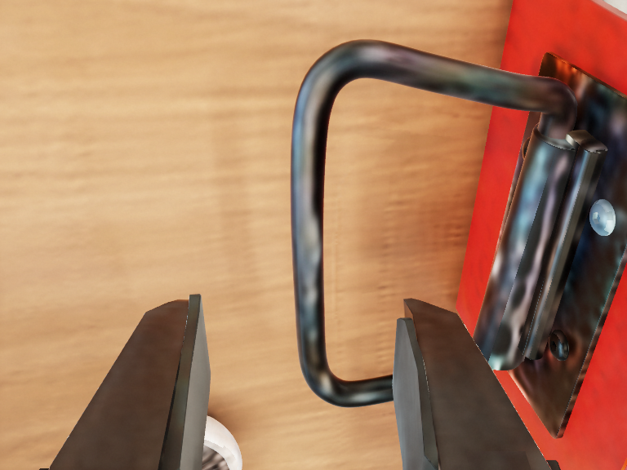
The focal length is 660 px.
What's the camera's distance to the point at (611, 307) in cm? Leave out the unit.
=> 13.9
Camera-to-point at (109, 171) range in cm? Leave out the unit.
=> 17.3
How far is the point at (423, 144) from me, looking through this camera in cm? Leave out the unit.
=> 18.6
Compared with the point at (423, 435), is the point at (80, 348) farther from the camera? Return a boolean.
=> true
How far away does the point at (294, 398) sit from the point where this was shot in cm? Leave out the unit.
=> 23.8
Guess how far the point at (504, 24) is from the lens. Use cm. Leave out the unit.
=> 17.0
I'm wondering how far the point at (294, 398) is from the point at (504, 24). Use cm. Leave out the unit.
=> 14.4
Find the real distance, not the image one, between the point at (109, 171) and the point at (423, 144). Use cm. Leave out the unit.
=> 8.6
